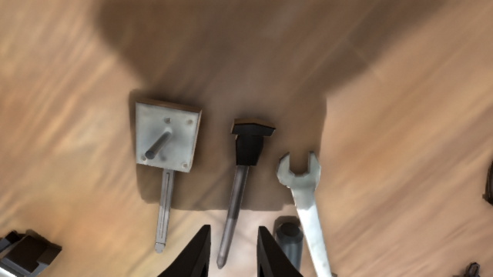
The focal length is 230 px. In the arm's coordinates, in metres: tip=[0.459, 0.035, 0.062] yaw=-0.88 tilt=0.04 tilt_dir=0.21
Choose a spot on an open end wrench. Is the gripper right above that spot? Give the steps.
Open end wrench: at (304, 205)
Spot straight below the gripper: (234, 194)
Gap right in the picture ≈ 0.043 m
Gap up in the picture ≈ -0.009 m
Picture right, in the arm's axes = (cos(yaw), sin(yaw)) = (cos(-0.88), sin(-0.88)) = (0.637, -0.771)
Picture up, in the arm's axes = (-sin(yaw), cos(yaw)) = (0.771, 0.637)
Move = gap right * picture right + gap up * picture up = 0.043 * (0.637, -0.771) + (-0.009) * (0.771, 0.637) = (0.020, -0.039) m
New position = tip + move = (0.459, 0.035) + (0.020, -0.039) = (0.479, -0.004) m
Distance to move = sqrt(0.020^2 + (-0.039)^2) = 0.044 m
Lined up (within 0.02 m)? 0.044 >= 0.02, so no
